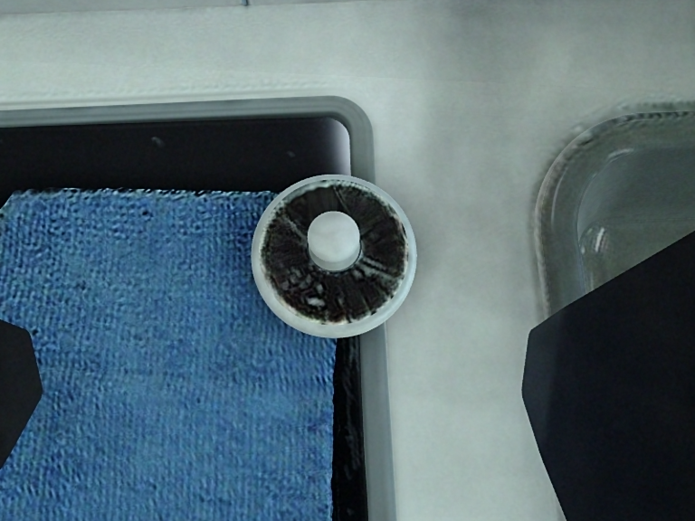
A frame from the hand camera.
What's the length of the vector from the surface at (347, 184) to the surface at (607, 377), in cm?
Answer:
I'd say 14.3 centimetres.
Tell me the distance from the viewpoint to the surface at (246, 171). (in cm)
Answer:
About 25.0 centimetres.
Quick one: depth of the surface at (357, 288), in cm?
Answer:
About 21.2 centimetres from the camera.
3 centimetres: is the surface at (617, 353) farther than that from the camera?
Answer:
Yes.
